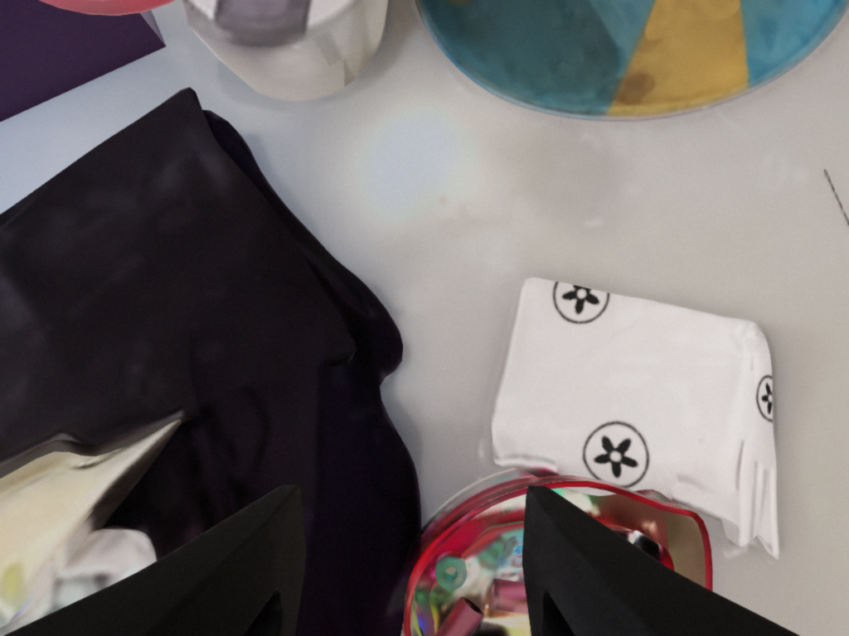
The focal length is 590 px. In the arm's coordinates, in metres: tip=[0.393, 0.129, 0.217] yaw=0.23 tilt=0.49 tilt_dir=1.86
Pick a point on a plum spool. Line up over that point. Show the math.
Plum spool: at (468, 612)
Where the gripper would land: (432, 442)
Gap right in the image: about 0.015 m
Gap up in the image: about -0.066 m
Image right, in the arm's axes = (cos(yaw), sin(yaw)) = (cos(0.23), sin(0.23)) = (0.974, 0.228)
Image up, in the arm's axes = (-sin(yaw), cos(yaw)) = (-0.228, 0.974)
Move = gap right * image right + gap up * image up = 0.015 * (0.974, 0.228) + (-0.066) * (-0.228, 0.974) = (0.030, -0.061) m
Goal = tip + move = (0.393, 0.129) + (0.030, -0.061) = (0.423, 0.068) m
Distance to move = sqrt(0.030^2 + (-0.061)^2) = 0.068 m
Already lined up (within 0.02 m)? 0.068 >= 0.02, so no
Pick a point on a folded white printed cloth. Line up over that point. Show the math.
Folded white printed cloth: at (637, 399)
Where the gripper would land: (432, 442)
Gap right in the image: about 0.095 m
Gap up in the image: about 0.021 m
Image right, in the arm's axes = (cos(yaw), sin(yaw)) = (cos(0.23), sin(0.23)) = (0.974, 0.228)
Image up, in the arm's axes = (-sin(yaw), cos(yaw)) = (-0.228, 0.974)
Move = gap right * image right + gap up * image up = 0.095 * (0.974, 0.228) + 0.021 * (-0.228, 0.974) = (0.088, 0.042) m
Goal = tip + move = (0.393, 0.129) + (0.088, 0.042) = (0.481, 0.171) m
Distance to move = sqrt(0.088^2 + 0.042^2) = 0.098 m
Already lined up (within 0.02 m)? 0.098 >= 0.02, so no
